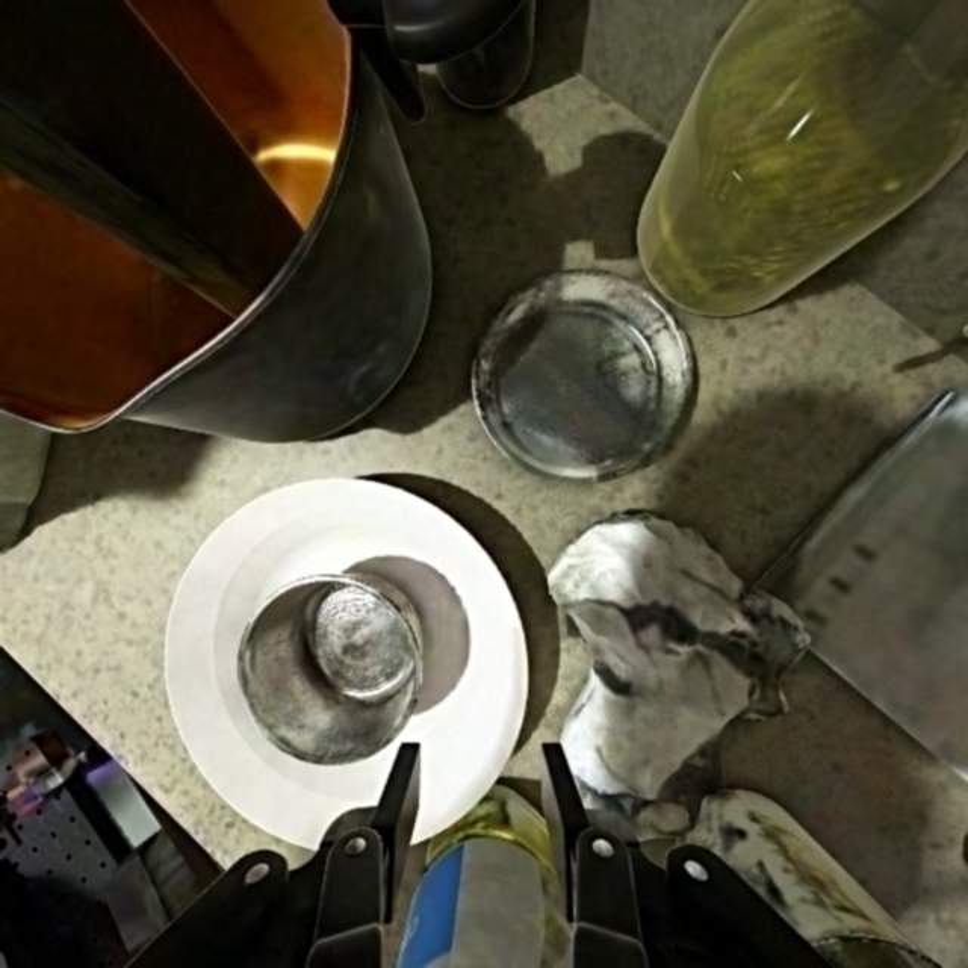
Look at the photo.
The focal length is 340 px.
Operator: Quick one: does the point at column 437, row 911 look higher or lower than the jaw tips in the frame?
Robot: Lower
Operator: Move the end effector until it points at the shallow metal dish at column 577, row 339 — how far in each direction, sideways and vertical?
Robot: 0.064 m to the right, then 0.214 m up
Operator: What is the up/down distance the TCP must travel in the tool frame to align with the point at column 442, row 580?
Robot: 0.051 m up
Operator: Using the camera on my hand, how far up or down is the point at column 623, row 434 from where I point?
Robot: 0.149 m up
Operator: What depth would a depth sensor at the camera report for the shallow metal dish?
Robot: Around 0.230 m
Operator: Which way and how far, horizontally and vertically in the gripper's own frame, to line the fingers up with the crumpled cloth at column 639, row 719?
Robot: 0.081 m to the right, then 0.011 m down
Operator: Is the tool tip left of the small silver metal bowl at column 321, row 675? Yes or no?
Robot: No
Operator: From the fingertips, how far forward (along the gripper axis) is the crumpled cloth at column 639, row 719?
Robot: Around 0.055 m
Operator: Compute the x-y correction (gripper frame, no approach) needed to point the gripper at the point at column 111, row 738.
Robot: 0.288 m to the left, then 0.075 m down
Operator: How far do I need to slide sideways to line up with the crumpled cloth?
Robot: 0.081 m to the right
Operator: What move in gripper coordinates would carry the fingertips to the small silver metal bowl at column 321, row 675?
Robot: 0.115 m to the left, then 0.017 m down, then 0.123 m forward
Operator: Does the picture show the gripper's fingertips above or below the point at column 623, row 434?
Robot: Below
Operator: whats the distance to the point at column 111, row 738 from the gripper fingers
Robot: Around 0.334 m
